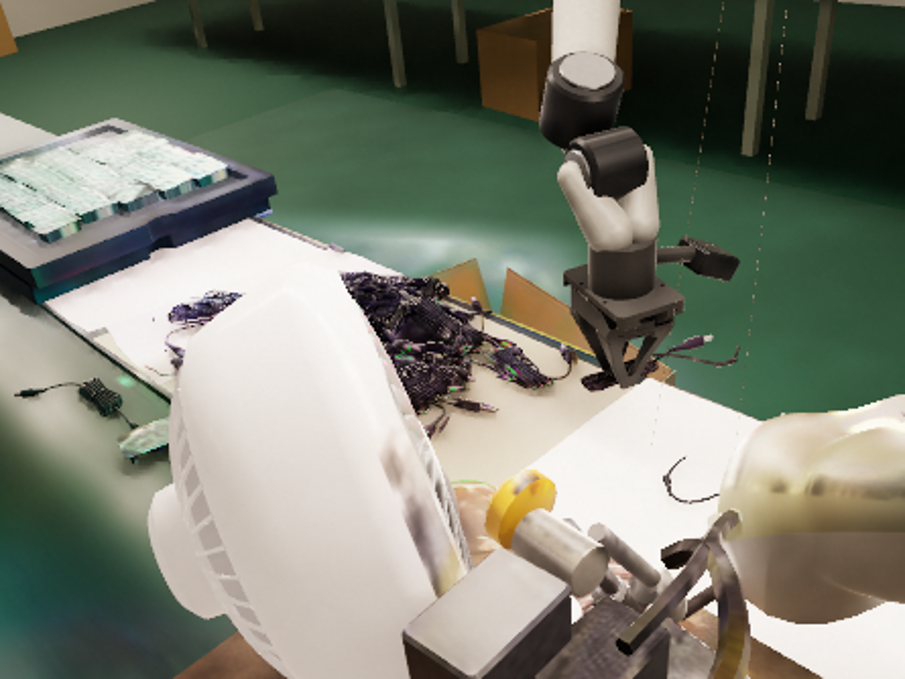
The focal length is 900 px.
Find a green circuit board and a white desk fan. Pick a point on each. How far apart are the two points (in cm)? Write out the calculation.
Green circuit board: pixel (147, 444), depth ≈ 94.9 cm
White desk fan: pixel (283, 480), depth ≈ 40.7 cm
Offset across the image ≈ 22.6 cm
Depth offset = 94.9 − 40.7 = 54.2 cm
Distance = √(offset across the image² + depth offset²) = √(22.6² + 54.2²) = 58.7 cm
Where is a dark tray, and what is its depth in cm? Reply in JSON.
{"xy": [143, 255], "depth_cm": 135.3}
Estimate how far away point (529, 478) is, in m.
0.431
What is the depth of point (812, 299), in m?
2.468
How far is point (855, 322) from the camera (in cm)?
235.3
